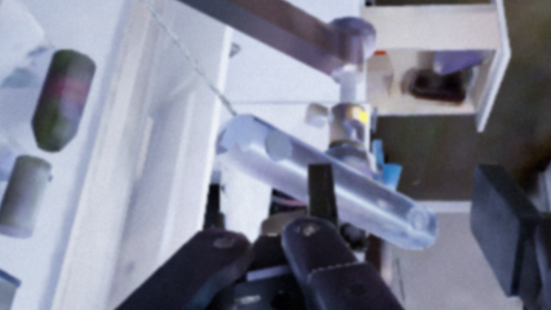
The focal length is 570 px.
- Compare the depth of point (x=287, y=259) and point (x=65, y=103); which is closer to the camera? Format: JSON
- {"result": "point (x=287, y=259)"}
- From this vantage point, how far off is point (x=370, y=287)? Answer in inches. Format: JSON
- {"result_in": 3.6}
- Is it more than 2.2 inches from the camera to point (x=386, y=301)? Format: JSON
- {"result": true}
- Between point (x=489, y=261) and point (x=338, y=281), which is nearer the lens? Format: JSON
- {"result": "point (x=338, y=281)"}
- What's the depth to point (x=161, y=299)? Answer in inches. Format: JSON
- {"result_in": 3.9}
